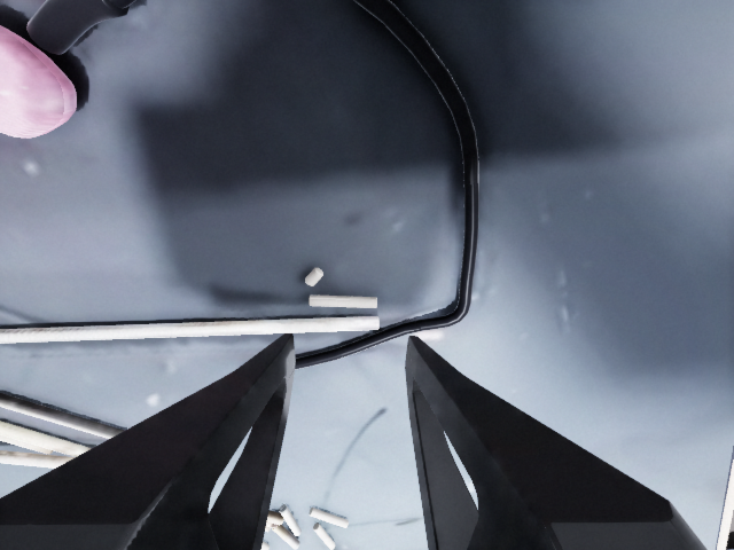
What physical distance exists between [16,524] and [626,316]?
19.1cm

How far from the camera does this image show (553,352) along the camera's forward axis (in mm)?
156

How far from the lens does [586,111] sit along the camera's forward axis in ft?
0.355

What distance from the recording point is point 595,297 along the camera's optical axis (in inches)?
5.60

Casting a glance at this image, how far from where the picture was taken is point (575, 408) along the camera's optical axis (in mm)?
175

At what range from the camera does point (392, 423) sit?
17.6 cm

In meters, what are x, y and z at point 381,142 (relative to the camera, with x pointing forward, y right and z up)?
(0.111, 0.005, 0.045)

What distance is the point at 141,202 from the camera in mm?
117

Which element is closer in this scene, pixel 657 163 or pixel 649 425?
pixel 657 163

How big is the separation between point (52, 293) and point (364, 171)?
13.5cm

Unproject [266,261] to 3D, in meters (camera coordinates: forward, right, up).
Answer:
(0.130, -0.040, 0.005)

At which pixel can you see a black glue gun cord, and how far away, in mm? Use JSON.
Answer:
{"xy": [383, 7], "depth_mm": 89}

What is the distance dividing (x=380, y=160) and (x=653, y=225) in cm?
10.9

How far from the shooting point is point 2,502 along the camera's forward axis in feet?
0.125

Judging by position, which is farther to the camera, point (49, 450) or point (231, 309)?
point (49, 450)

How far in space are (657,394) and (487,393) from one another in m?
0.167

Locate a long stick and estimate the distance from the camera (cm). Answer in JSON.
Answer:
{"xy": [103, 330], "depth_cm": 13.6}

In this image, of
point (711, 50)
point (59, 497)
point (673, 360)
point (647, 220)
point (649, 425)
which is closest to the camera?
point (59, 497)

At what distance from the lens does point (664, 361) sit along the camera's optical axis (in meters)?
0.161
